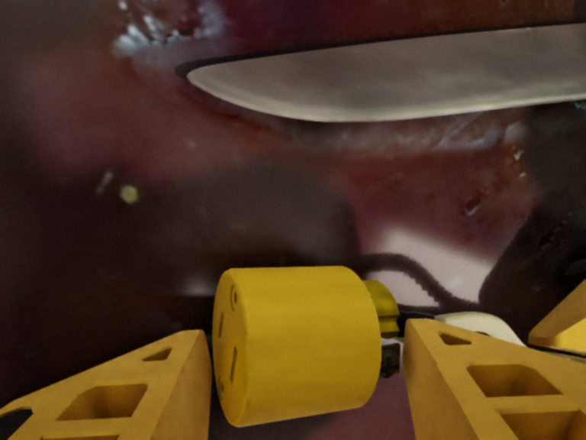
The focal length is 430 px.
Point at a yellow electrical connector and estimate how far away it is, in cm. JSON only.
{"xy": [340, 318], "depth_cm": 8.4}
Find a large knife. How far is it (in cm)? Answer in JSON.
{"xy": [291, 92], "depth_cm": 9.3}
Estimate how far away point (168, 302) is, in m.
0.099
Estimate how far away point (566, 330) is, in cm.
11.6
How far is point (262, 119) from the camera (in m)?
0.104
